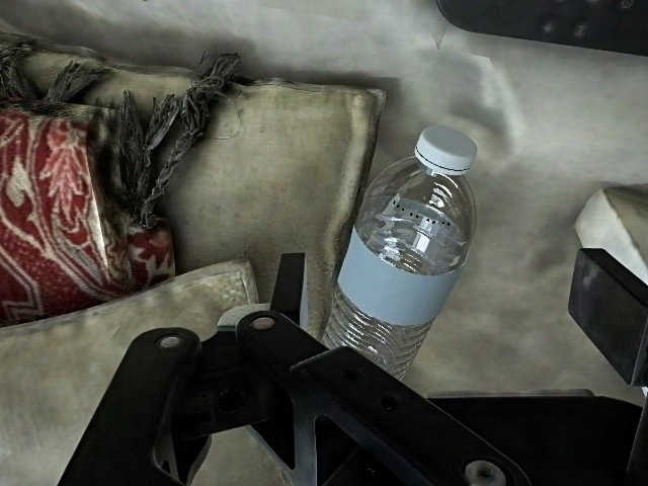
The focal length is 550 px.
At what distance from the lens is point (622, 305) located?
13.4 centimetres

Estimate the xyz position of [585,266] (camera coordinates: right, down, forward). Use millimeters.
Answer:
(73, 7, 152)

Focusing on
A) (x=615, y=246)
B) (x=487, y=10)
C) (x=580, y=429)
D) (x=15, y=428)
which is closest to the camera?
(x=580, y=429)

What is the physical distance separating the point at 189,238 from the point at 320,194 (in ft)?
0.222

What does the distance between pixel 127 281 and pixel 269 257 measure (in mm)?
69

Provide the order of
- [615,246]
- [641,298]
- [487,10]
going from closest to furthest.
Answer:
[641,298] < [487,10] < [615,246]

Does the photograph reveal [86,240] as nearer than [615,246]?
Yes

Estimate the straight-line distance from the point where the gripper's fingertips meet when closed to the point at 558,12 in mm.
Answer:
110

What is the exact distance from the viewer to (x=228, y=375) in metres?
0.111

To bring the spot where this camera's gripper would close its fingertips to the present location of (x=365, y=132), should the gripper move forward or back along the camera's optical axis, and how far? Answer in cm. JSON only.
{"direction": "forward", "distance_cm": 9.8}

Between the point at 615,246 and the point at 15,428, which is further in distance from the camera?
the point at 615,246

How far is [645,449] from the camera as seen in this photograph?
75mm

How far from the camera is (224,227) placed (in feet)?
0.878

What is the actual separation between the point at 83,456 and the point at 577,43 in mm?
212

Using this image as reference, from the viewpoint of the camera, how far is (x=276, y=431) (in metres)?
0.117

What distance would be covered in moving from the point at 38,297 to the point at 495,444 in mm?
235

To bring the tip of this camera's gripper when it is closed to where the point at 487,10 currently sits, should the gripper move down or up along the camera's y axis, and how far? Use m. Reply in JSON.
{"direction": "up", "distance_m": 0.094}

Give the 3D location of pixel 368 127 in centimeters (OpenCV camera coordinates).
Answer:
(2.2, -5.7, 26.9)

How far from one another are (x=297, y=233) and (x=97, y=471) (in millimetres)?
203

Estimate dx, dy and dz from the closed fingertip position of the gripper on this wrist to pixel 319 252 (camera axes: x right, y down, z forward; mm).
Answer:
(-36, -2, 114)

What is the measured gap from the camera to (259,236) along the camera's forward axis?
0.893ft

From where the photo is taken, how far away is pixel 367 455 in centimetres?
8.3

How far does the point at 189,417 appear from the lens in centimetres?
11.4

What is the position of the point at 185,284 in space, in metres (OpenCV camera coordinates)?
(-0.061, 0.018, 0.243)

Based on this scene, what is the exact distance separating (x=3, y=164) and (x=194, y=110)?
3.31 inches

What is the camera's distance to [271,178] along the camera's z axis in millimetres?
264

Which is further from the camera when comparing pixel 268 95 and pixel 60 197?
pixel 268 95
